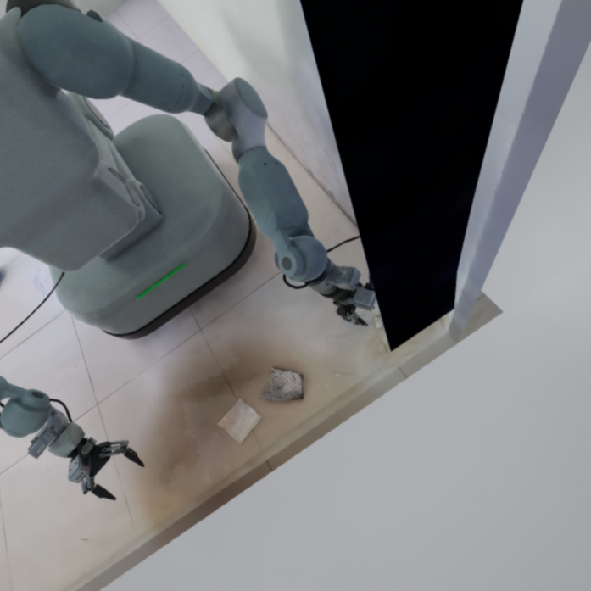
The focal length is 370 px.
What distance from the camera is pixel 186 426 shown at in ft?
3.424

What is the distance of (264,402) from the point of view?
100.6cm

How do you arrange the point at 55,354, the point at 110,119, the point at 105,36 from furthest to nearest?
the point at 110,119 > the point at 55,354 > the point at 105,36

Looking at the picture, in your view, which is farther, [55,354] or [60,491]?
[55,354]

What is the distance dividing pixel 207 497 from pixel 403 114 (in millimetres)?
999

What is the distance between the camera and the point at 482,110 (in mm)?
292

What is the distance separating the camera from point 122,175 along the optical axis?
969 mm

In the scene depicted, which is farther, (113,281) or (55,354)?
(55,354)

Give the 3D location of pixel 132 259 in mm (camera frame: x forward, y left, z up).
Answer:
(960, 423, 92)

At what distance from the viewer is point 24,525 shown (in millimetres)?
1076

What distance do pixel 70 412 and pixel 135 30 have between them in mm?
1891

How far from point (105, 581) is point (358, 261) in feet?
3.519

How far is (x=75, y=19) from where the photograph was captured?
48.8 centimetres

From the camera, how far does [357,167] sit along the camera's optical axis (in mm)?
263

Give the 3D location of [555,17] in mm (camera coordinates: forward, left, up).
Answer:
(252, -173, 185)

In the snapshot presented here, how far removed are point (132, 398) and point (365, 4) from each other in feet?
3.857

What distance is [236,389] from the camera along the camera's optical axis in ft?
3.417
